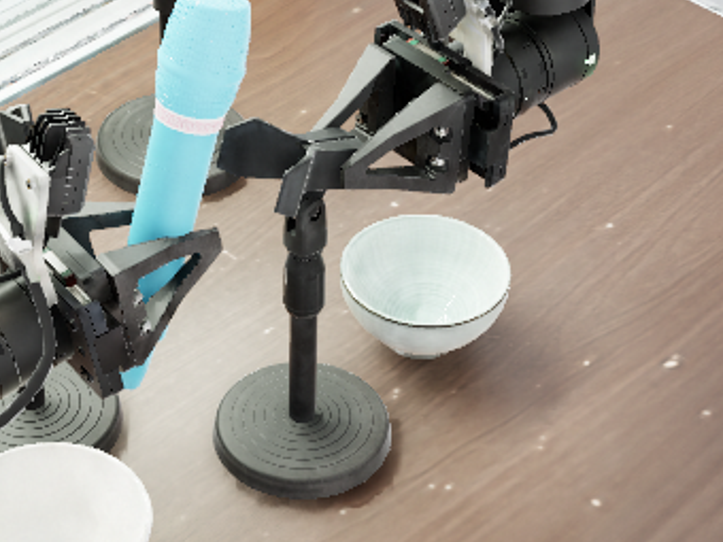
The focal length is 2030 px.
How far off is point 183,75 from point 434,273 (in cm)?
37.3

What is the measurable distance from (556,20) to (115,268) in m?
0.338

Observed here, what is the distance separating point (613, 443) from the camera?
1283 millimetres

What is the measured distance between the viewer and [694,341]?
4.452ft

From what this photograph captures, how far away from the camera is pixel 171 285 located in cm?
109.1

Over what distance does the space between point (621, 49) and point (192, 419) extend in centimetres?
52.5

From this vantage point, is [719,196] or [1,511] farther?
[719,196]

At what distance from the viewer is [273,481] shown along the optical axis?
1.227 m

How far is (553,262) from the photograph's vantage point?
4.632 feet

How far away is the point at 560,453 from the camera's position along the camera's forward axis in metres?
1.274

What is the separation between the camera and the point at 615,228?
1442 millimetres

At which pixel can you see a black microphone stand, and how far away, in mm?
(292, 432), 1250 mm

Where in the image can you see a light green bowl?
[439,300]

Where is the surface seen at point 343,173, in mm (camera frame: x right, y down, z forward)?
(-10, -54, 1131)

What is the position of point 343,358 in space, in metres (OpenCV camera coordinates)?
(-0.012, 0.057, 1.331)

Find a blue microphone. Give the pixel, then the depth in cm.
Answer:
(186, 96), 103.6 cm

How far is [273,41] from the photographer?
1.601 m

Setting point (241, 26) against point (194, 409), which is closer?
point (241, 26)

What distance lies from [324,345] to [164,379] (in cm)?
10.9

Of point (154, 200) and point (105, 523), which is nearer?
point (154, 200)
